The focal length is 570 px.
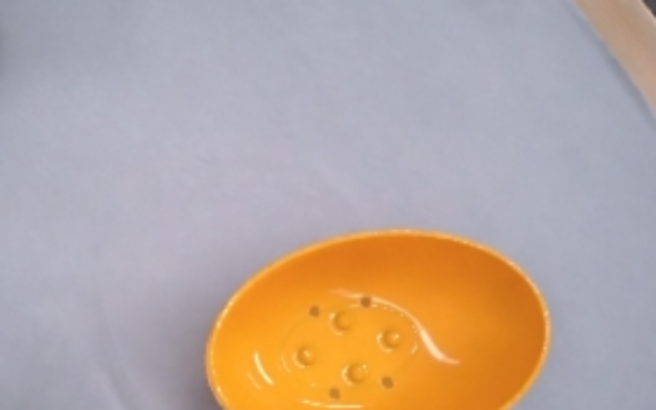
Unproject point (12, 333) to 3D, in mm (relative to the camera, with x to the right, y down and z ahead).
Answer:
(-124, 51, 200)

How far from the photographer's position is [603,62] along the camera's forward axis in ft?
1.228

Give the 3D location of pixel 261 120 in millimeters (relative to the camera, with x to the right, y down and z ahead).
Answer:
(-35, -40, 276)

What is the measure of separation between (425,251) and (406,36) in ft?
0.466

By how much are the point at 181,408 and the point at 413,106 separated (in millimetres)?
191

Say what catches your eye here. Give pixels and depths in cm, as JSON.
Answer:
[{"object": "orange bowl", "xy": [408, 347], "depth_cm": 24.0}]

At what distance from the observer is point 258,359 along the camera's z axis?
211 mm

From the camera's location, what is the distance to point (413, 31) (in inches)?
12.98

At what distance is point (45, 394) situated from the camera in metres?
0.198

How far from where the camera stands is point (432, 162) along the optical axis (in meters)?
0.305

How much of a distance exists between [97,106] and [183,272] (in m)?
0.086

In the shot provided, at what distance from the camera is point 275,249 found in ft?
0.840

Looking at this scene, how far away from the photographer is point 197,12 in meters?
0.283

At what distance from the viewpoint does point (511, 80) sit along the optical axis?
0.344m
